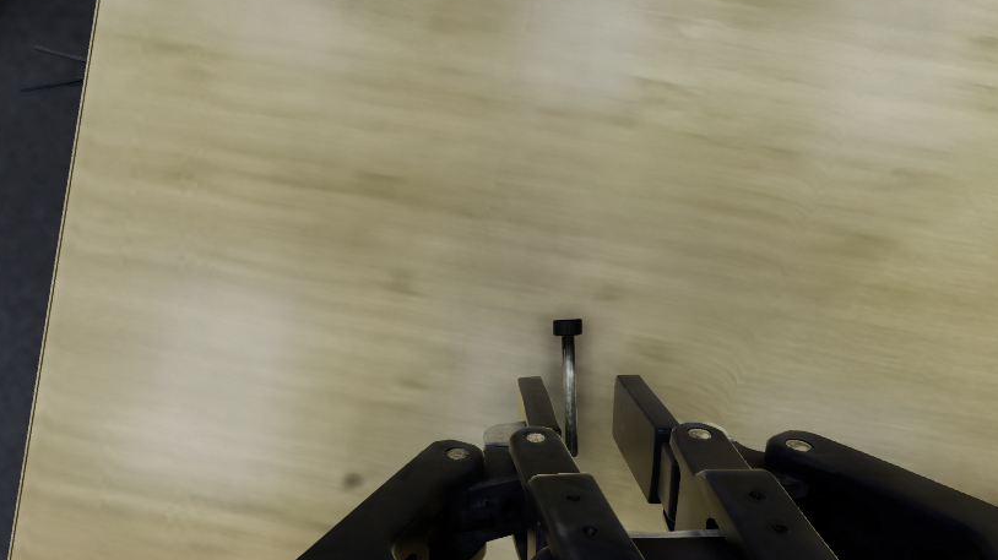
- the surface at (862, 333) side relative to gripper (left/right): Right.
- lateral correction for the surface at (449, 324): Left.
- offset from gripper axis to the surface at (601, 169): 11 millimeters right, 68 millimeters up.
